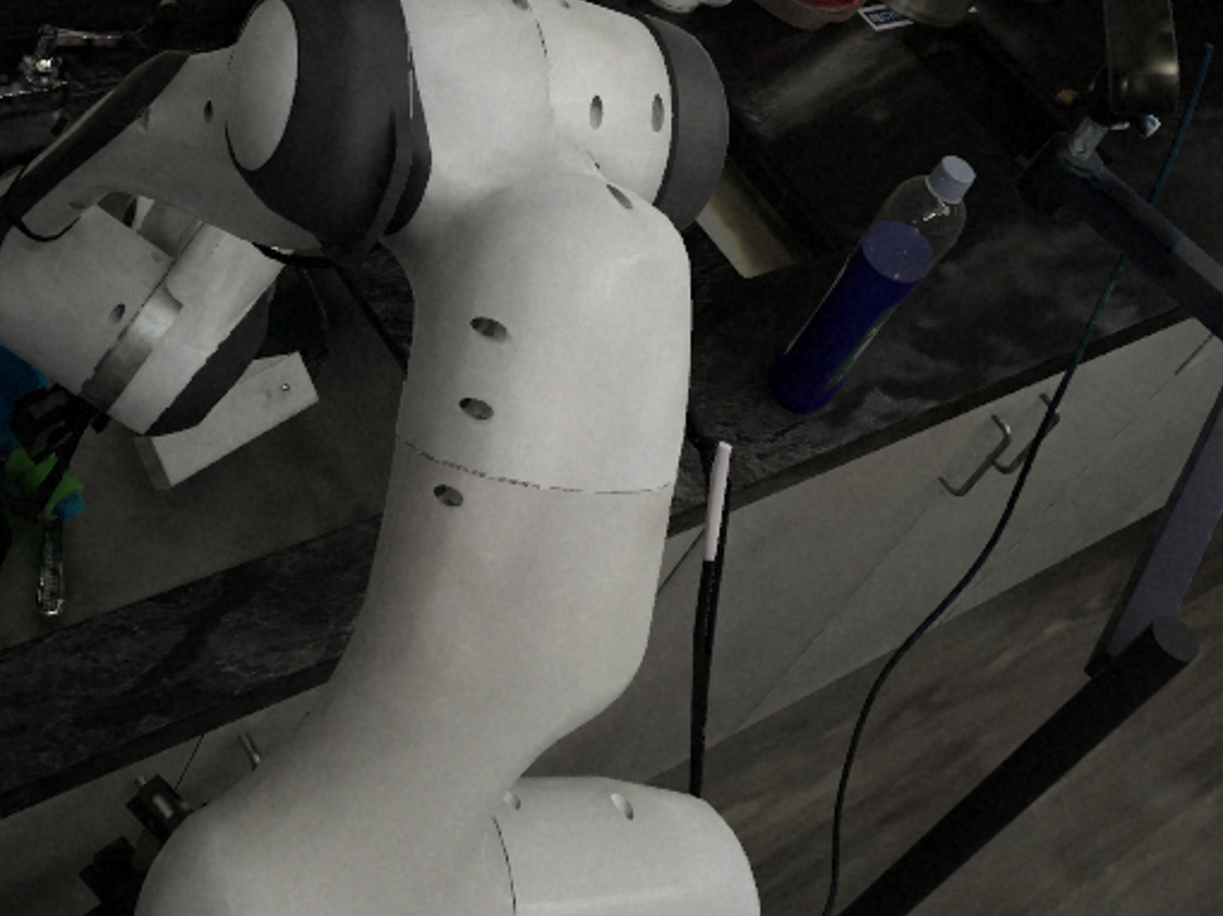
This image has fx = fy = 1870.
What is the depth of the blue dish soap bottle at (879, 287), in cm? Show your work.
Physical span ≈ 5.4 cm
Endpoints: (844, 263), (901, 303)
Span in pixels = √((901 - 844)² + (303 - 263)²) = 70 px
Distance = focal length · physical span / span in pixels = 1870 · 5.4 / 70 = 144.3 cm
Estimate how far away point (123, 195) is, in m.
1.577
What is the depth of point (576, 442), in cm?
66.9
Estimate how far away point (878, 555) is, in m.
1.987
